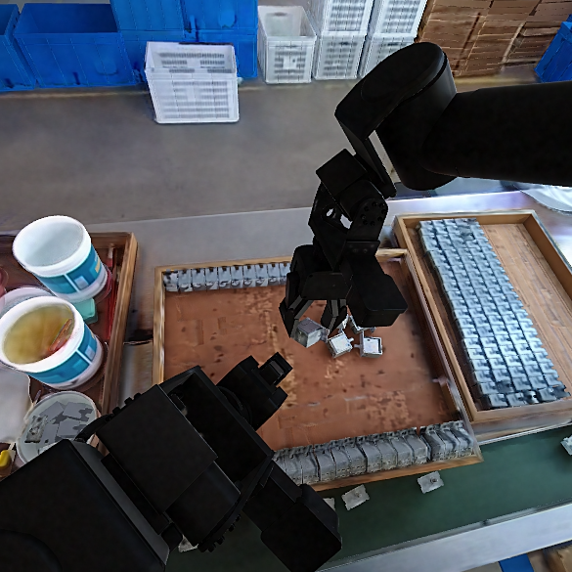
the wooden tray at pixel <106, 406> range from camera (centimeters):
61.7
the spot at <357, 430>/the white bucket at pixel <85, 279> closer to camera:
spot at <357, 430>
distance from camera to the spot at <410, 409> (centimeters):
60.8
